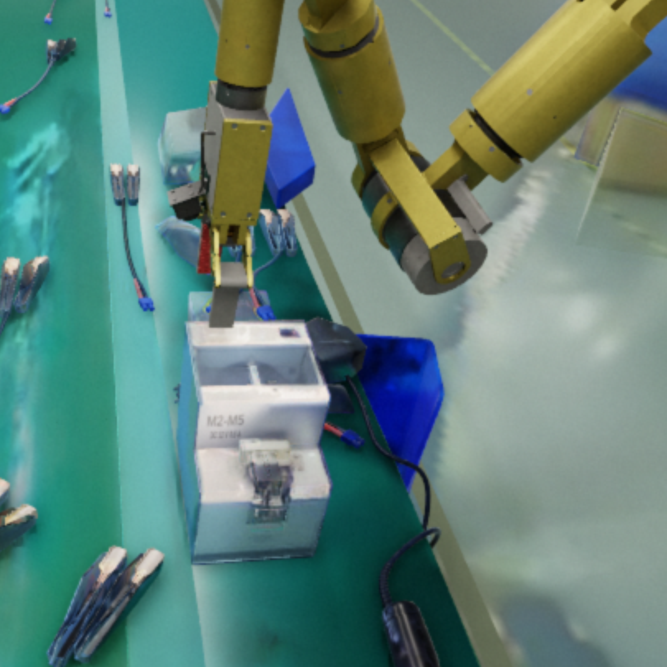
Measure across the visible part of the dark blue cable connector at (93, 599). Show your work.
Physical size ≈ 5.2 cm
Opposite edges: (77, 586), (121, 621)
Size in pixels = √((121 − 77)² + (621 − 586)²) = 56 px
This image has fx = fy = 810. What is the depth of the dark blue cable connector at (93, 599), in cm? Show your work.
Depth = focal length × physical size / size in pixels = 810 × 5.2 / 56 = 75.2 cm
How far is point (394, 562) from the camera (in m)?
0.819
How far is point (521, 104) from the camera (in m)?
0.684
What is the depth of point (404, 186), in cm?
73.8
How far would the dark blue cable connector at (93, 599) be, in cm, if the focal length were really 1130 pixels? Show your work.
Depth = focal length × physical size / size in pixels = 1130 × 5.2 / 56 = 104.9 cm
